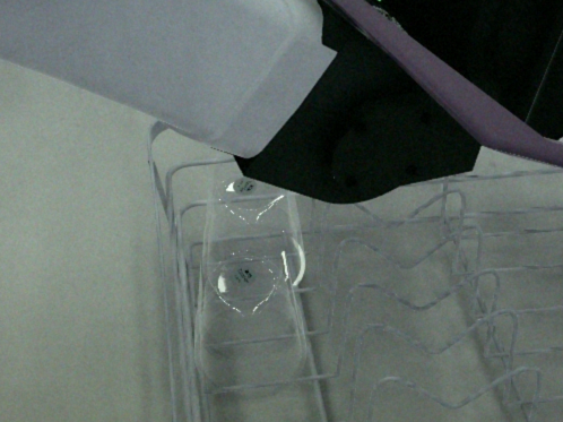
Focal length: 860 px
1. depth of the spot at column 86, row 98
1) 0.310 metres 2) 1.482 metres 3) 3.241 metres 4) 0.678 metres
4) 0.678 metres
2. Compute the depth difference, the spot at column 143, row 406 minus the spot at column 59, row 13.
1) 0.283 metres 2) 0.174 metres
1) 0.283 metres
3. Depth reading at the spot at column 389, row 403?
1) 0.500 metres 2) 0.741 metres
1) 0.500 metres
